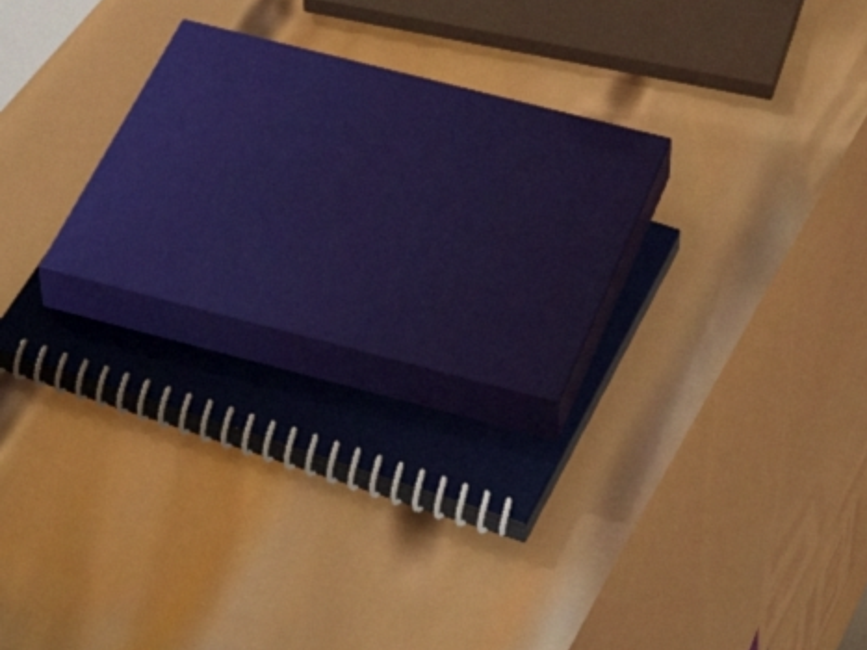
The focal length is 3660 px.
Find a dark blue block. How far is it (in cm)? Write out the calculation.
Location: (416, 275)
Edges: (103, 155), (621, 291)
Size in the image = sqrt((621 - 103)**2 + (291 - 155)**2) = 536 px
Actual size ~ 20.4 cm
Distance from the camera = focal length * actual size / size in the image = 3660 * 20.4 / 536 = 139.3 cm
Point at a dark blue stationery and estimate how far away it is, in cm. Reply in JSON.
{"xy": [151, 370], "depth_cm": 133.1}
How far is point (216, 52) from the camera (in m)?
1.415
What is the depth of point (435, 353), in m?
1.312
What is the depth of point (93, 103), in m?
1.446
